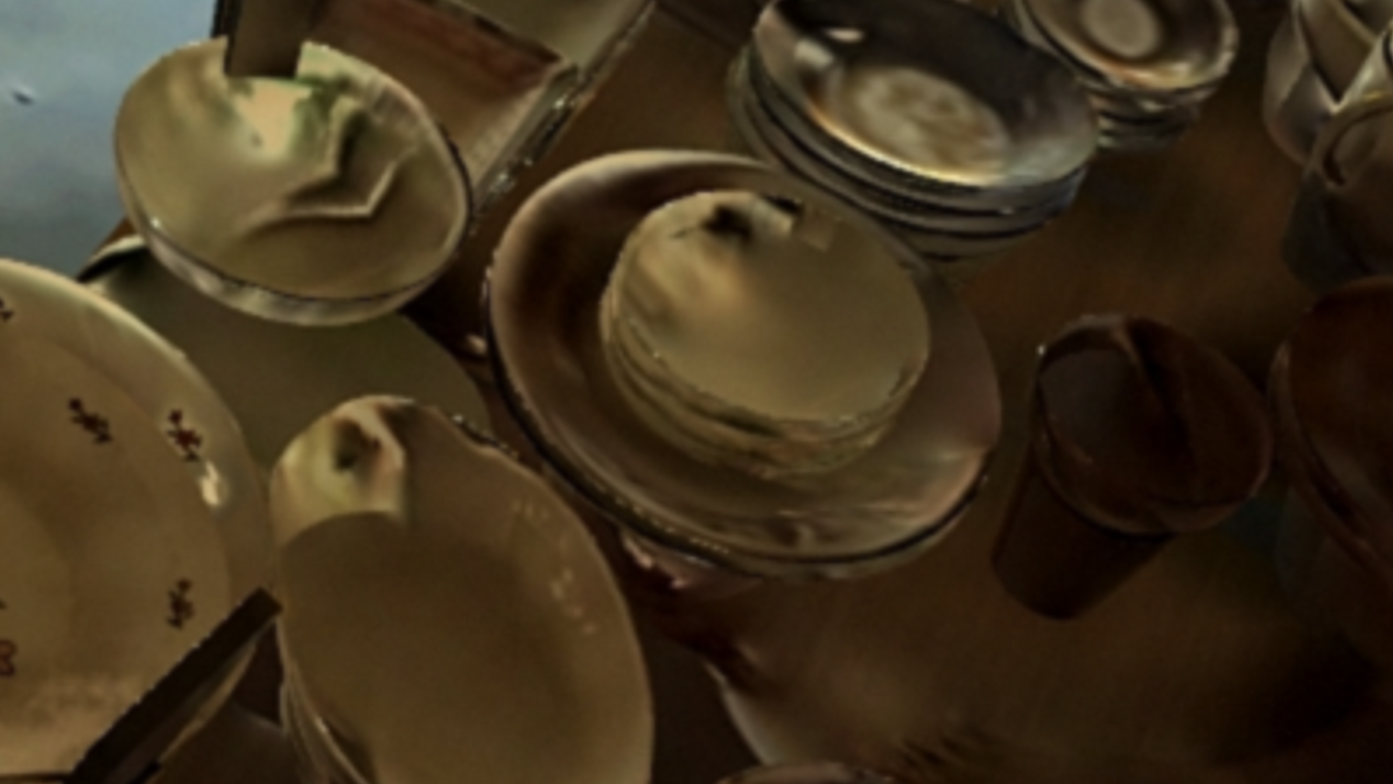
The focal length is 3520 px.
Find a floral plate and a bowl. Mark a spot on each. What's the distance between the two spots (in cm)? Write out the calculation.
Floral plate: pixel (166, 365), depth ≈ 114.7 cm
Bowl: pixel (264, 173), depth ≈ 111.7 cm
Difference across the image ≈ 6.8 cm
Depth difference = 114.7 - 111.7 = 3.0 cm
Straight-line distance = √(difference across the image² + depth difference²) = √(6.8² + 3.0²) = 7.4 cm
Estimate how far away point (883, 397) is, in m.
1.24
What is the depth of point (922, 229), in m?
1.32
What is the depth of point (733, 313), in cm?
127.7
